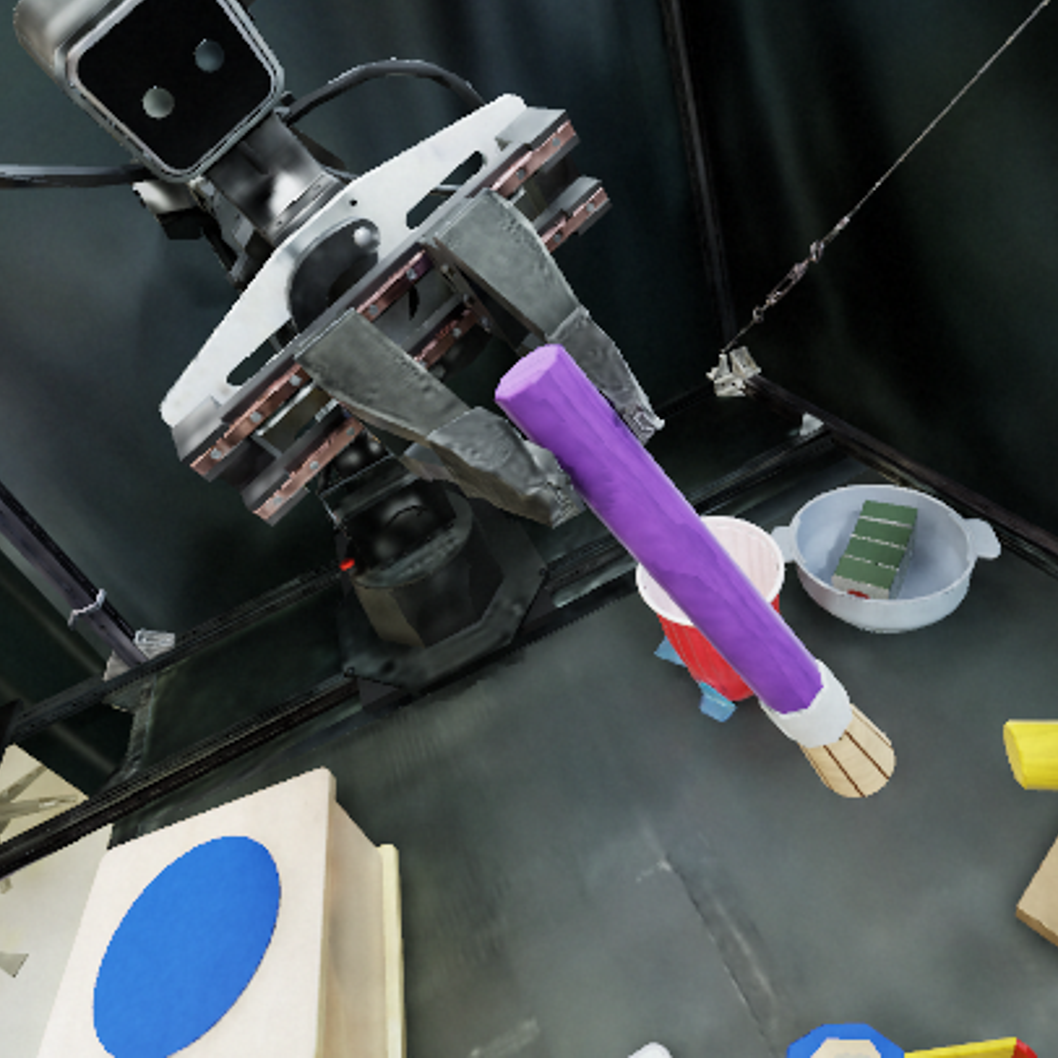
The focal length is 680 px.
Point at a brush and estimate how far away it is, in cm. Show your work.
Location: (717, 598)
Edges: (671, 599), (727, 551)
Apparent span = √((727 - 671)² + (599 - 551)²) = 74 px
Physical span ≈ 1.7 cm
Depth = focal length · physical span / apparent span = 680 · 1.7 / 74 = 15.6 cm
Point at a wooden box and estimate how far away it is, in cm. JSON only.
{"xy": [355, 1012], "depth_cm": 36.2}
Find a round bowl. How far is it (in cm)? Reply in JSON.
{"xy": [952, 569], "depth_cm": 51.0}
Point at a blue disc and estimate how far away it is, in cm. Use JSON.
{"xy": [217, 897], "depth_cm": 37.3}
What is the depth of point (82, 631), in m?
0.717
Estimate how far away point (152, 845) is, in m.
0.417
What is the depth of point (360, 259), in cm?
20.2
